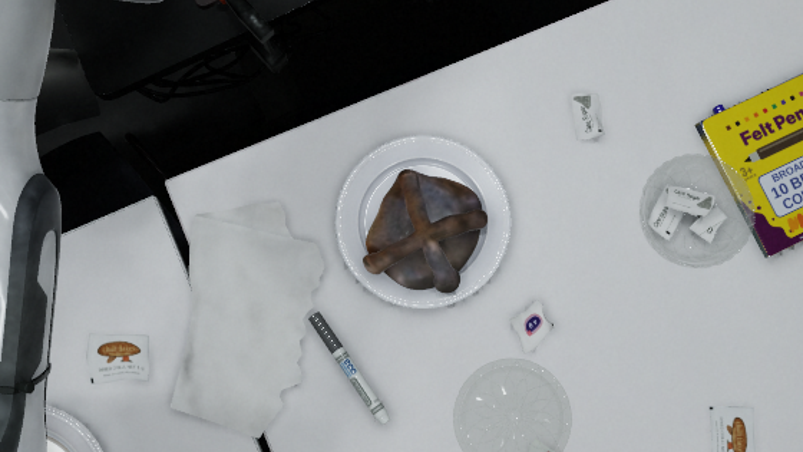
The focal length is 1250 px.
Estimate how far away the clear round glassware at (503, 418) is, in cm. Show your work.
True size ~ 12.5 cm
Endpoints: (453, 418), (572, 418)
Size in pixels = 572 - 453 = 119 px
Depth = focal length * true size / size in pixels = 1250 * 12.5 / 119 = 131.3 cm
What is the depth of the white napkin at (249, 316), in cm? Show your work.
True size ~ 24.1 cm
Endpoints: (236, 430), (263, 203)
Size in pixels = sqrt((263 - 236)**2 + (430 - 203)**2) = 229 px
Depth = focal length * true size / size in pixels = 1250 * 24.1 / 229 = 131.6 cm
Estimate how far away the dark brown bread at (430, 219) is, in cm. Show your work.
True size ~ 12.6 cm
Endpoints: (401, 285), (448, 179)
Size in pixels = sqrt((448 - 401)**2 + (285 - 179)**2) = 116 px
Depth = focal length * true size / size in pixels = 1250 * 12.6 / 116 = 135.8 cm
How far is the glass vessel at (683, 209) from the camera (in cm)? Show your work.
True size ~ 12.3 cm
Endpoints: (639, 205), (754, 216)
Size in pixels = sqrt((754 - 639)**2 + (216 - 205)**2) = 116 px
Depth = focal length * true size / size in pixels = 1250 * 12.3 / 116 = 132.5 cm
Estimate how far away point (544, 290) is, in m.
1.358
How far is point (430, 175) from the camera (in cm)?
138.1
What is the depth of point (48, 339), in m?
0.856
